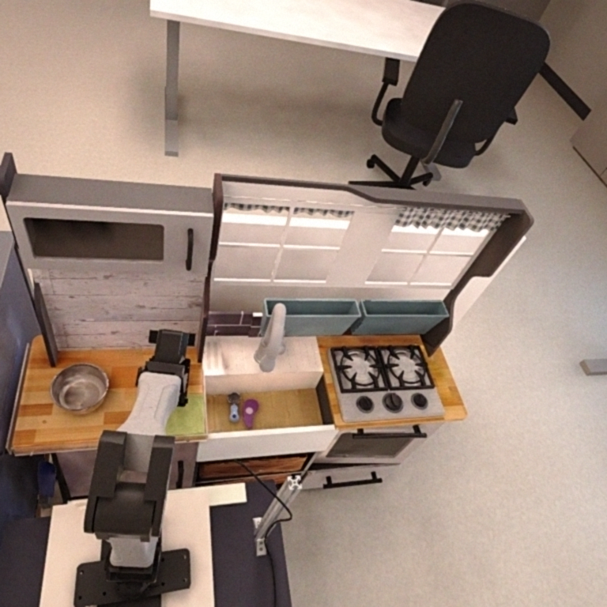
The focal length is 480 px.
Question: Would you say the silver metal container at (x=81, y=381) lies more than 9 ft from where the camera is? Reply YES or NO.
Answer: NO

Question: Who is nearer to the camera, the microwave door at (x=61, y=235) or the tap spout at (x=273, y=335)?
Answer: the microwave door

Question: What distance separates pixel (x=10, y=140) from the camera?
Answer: around 7.6 ft

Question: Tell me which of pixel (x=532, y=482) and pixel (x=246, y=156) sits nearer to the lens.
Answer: pixel (x=532, y=482)

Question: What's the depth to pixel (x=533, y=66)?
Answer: around 6.1 ft

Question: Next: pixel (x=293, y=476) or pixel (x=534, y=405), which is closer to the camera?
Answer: pixel (x=293, y=476)

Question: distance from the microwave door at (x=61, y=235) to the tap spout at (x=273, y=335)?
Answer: around 1.5 ft

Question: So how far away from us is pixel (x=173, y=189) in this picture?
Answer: around 2.8 ft

